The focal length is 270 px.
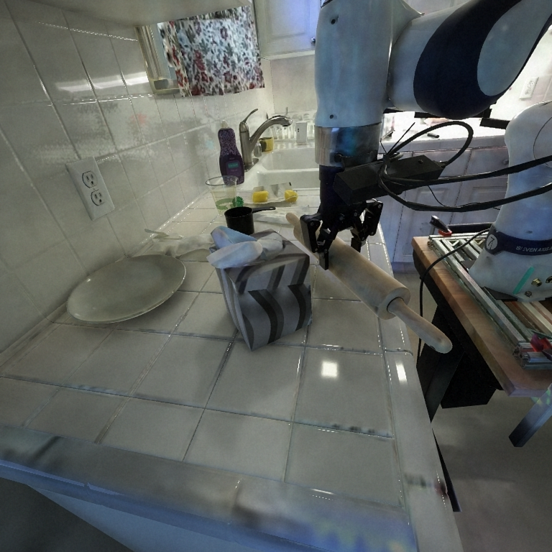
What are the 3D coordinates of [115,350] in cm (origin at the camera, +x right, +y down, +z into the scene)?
(-25.6, 11.8, 43.3)

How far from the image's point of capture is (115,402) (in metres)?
0.36

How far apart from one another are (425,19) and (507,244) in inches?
20.68

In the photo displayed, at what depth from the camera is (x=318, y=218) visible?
1.386 feet

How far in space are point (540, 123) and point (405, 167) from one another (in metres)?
0.41

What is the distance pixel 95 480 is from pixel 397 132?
2169 mm

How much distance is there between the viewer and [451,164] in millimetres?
1569

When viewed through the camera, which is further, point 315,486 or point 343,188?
point 343,188

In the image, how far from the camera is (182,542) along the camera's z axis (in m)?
0.50

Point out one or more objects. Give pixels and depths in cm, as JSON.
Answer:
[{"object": "purple dish soap bottle", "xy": [229, 162], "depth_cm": 108.1}, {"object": "striped tissue box", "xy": [266, 302], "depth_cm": 37.0}, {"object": "black measuring cup", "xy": [239, 218], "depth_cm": 68.2}, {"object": "crumpled white paper", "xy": [205, 241], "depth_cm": 69.9}, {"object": "large plate", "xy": [137, 290], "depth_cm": 54.9}, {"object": "rolling pin", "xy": [375, 295], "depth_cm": 37.8}]

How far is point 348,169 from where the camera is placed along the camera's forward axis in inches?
13.45

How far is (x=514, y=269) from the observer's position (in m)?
0.62

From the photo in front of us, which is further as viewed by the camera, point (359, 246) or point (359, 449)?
point (359, 246)

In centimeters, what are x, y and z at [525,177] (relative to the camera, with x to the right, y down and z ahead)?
(52.0, -20.5, 56.9)

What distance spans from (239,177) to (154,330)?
830mm

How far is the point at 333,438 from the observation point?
0.30 metres

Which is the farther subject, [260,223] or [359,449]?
[260,223]

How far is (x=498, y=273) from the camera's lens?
2.128ft
